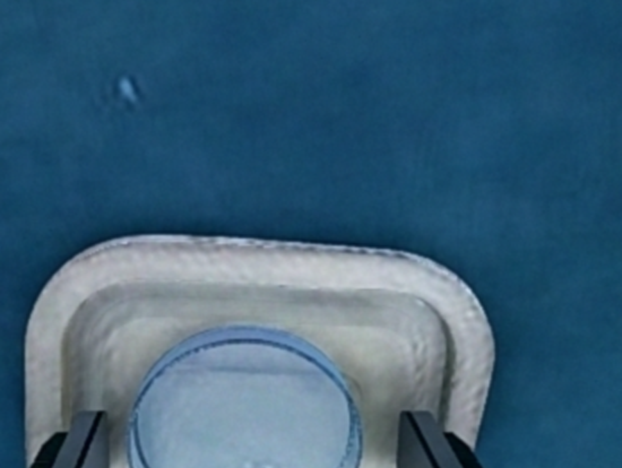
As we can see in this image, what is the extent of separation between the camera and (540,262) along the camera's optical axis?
0.16 m

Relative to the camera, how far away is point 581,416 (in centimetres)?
17.6

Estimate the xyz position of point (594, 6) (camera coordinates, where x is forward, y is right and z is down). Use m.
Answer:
(0.141, 0.067, -0.056)

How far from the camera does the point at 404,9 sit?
0.13m

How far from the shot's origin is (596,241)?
160 mm

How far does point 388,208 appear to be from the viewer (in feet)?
0.49

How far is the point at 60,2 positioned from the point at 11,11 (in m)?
0.01

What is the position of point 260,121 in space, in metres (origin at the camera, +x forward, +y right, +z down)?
(0.137, -0.014, -0.029)

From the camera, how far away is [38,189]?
0.440 ft

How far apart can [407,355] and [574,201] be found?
0.06 meters

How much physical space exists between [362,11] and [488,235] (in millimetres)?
67

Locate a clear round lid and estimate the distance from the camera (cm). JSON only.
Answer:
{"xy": [214, 431], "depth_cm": 15.3}

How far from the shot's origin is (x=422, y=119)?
0.469ft

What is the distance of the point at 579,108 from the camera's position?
0.485ft
